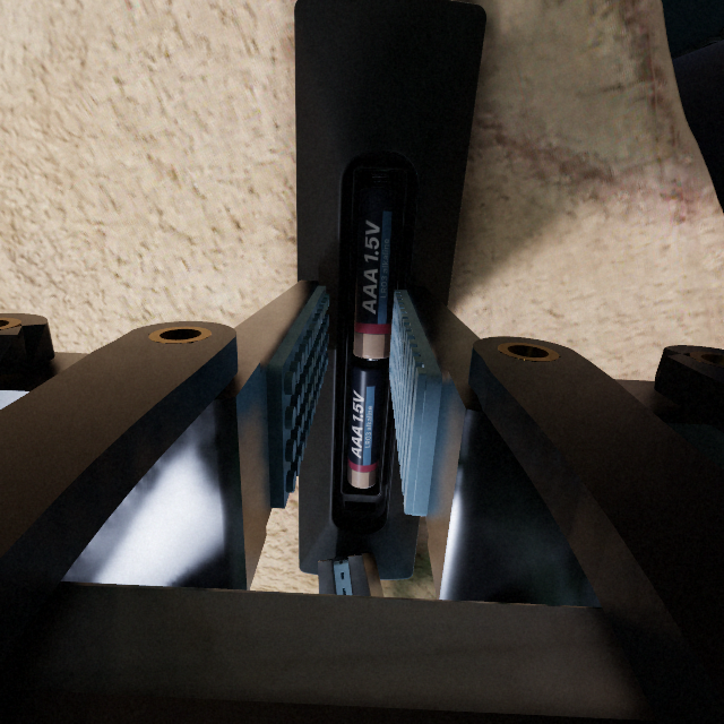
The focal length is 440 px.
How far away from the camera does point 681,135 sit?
0.114 metres

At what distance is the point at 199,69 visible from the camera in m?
0.112

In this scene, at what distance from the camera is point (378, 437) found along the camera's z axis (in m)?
0.139

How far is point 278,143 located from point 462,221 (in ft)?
0.179

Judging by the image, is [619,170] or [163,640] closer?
[163,640]

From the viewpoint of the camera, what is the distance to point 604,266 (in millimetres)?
128

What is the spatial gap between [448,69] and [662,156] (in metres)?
0.063

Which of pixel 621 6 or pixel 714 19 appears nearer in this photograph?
pixel 621 6

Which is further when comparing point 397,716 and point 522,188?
point 522,188

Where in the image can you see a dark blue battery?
(380, 281)

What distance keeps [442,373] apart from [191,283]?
0.339 ft

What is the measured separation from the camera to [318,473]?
14.3 cm

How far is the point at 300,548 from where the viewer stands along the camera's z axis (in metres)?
0.163

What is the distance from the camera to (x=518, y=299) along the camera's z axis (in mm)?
133

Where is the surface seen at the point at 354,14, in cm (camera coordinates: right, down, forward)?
(-0.2, -7.7, 9.8)

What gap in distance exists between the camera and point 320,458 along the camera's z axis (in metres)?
0.140

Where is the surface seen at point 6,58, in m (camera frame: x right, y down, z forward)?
(-0.091, -0.078, 0.112)
